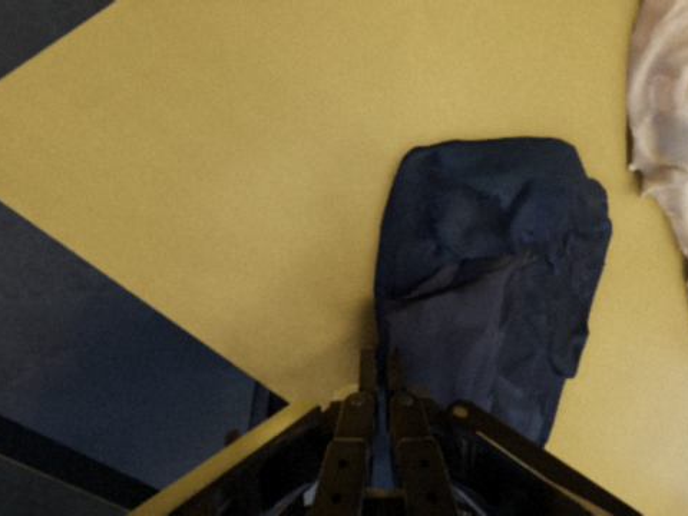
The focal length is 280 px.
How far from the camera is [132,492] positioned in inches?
7.10

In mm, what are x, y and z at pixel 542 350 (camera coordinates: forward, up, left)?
(200, -72, -155)

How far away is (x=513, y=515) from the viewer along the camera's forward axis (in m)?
0.077

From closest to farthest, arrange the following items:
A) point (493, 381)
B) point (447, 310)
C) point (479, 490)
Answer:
point (479, 490)
point (447, 310)
point (493, 381)

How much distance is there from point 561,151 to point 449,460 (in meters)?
0.222

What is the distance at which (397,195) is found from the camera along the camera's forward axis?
0.173m

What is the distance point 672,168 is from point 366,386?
11.22 inches

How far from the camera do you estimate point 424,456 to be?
0.248 feet

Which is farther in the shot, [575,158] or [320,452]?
[575,158]

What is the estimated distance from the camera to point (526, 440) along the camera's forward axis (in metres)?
0.081

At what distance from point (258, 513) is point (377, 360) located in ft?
0.344

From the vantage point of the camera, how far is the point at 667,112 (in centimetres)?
18.7

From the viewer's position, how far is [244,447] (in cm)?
9.0

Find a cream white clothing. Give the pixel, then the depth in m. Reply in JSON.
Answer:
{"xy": [681, 91], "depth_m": 0.179}

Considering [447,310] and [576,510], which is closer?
[576,510]

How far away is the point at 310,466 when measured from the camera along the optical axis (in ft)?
0.324

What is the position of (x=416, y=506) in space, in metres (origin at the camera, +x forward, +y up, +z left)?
(0.064, -0.058, -0.017)

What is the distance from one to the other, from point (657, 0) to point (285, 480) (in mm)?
392
